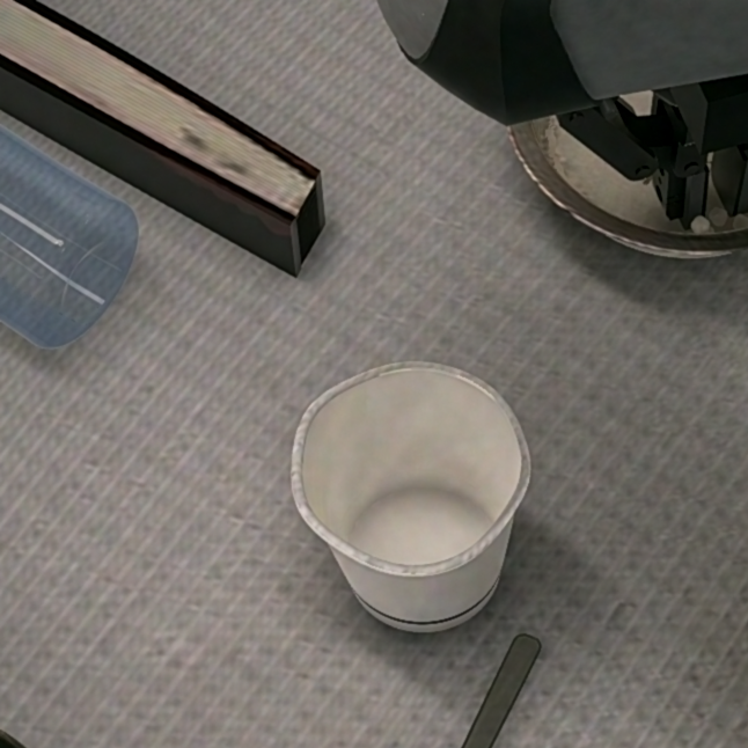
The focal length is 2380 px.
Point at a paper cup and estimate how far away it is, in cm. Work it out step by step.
Pixel: (408, 456)
Opposite edges: (331, 550), (518, 423)
Apparent span = √((518 − 331)² + (550 − 423)²) = 226 px
True span ≈ 7.3 cm
Depth = focal length × true span / apparent span = 2380 × 7.3 / 226 = 76.9 cm
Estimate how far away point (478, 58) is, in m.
0.546
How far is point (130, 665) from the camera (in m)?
0.800
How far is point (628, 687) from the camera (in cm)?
79.4
